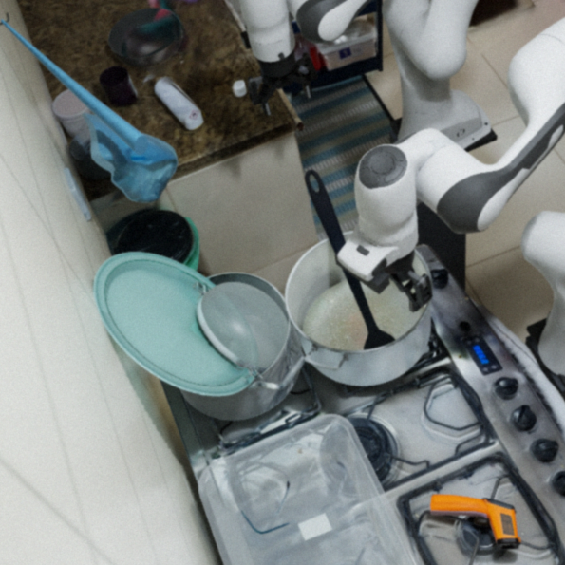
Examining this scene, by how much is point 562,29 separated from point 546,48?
43 mm

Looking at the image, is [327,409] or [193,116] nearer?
[327,409]

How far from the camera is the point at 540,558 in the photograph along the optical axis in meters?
1.601

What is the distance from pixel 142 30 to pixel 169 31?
82mm

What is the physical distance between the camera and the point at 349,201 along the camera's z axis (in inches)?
128.41

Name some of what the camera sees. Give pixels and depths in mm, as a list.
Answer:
- black spatula (334, 238): 1794 mm
- white spray can (190, 118): 2339 mm
- clear plastic box (327, 550): 1631 mm
- blue plastic bag (126, 155): 1920 mm
- round teal plastic tray (131, 311): 1629 mm
- mesh strainer (250, 340): 1677 mm

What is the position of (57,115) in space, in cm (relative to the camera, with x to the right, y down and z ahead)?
(-57.5, -42.7, 233.9)

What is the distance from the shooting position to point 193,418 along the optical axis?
1854mm

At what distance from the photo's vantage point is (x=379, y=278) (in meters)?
1.388

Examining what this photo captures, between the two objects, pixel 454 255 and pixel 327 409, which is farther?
pixel 454 255

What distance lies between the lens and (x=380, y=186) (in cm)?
127.2

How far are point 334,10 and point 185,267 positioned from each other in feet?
1.843

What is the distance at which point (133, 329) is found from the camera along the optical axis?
159.6 centimetres

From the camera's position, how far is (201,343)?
1685mm

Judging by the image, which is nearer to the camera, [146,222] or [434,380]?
[434,380]

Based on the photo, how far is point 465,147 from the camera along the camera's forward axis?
219.2 centimetres

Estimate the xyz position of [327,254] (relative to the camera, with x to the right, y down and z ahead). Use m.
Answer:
(0.090, -0.055, 1.842)

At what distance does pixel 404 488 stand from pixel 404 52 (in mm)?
940
